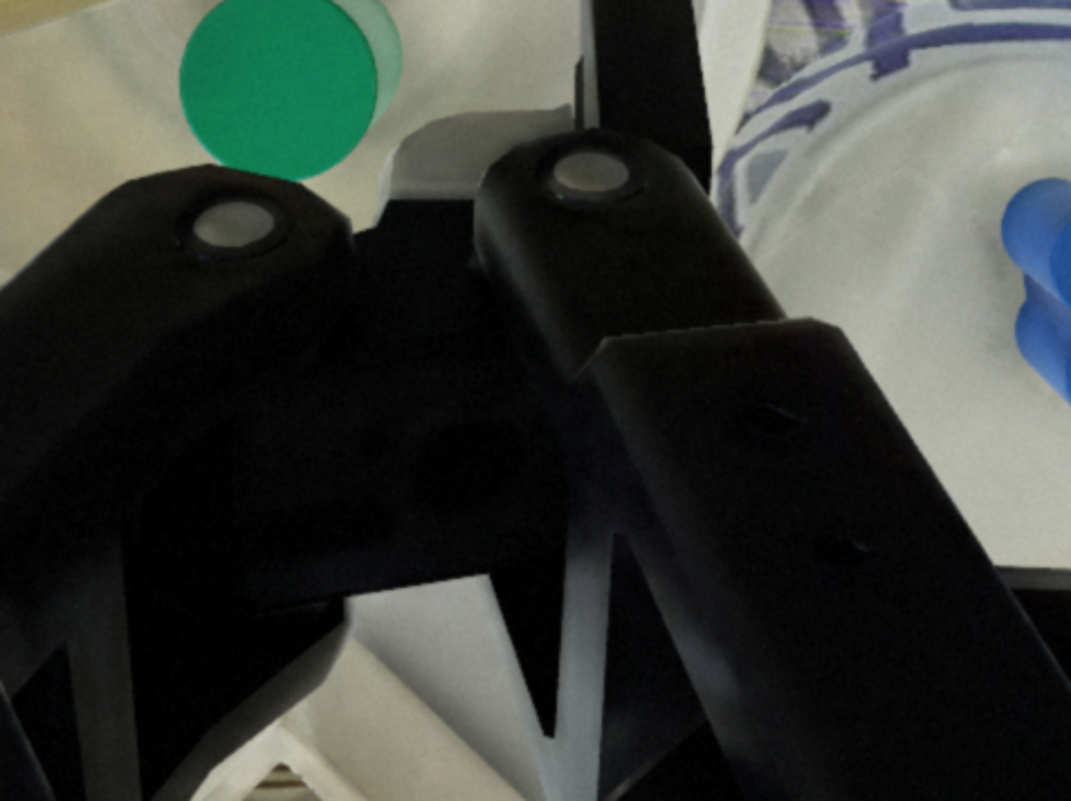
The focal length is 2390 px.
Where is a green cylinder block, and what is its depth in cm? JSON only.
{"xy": [331, 84], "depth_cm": 35.3}
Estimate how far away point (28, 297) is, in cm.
11.3
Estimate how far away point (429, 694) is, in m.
0.427
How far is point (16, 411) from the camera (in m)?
0.105
